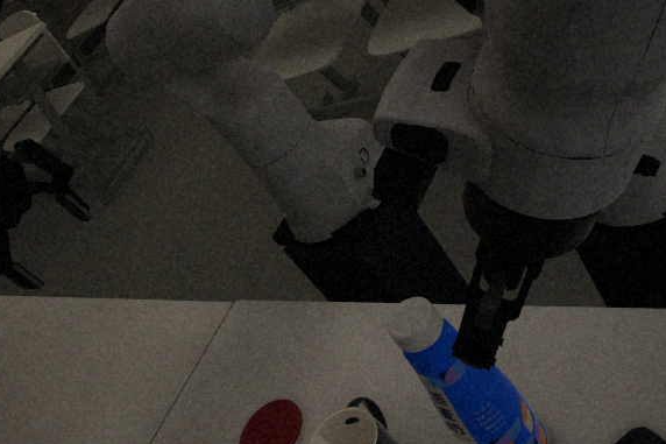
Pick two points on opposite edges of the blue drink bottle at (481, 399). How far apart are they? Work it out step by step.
Actual size: about 6.6 cm
Edges: (447, 426), (509, 378)
Size in pixels = sqrt((509 - 447)^2 + (426 - 378)^2) = 78 px
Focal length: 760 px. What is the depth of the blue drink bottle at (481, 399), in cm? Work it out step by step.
Depth = focal length * actual size / size in pixels = 760 * 6.6 / 78 = 64.3 cm
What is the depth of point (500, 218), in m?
0.394
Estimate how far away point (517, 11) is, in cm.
28.9
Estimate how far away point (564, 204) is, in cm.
35.9
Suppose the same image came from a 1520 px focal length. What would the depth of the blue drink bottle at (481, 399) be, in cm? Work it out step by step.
Depth = focal length * actual size / size in pixels = 1520 * 6.6 / 78 = 128.6 cm
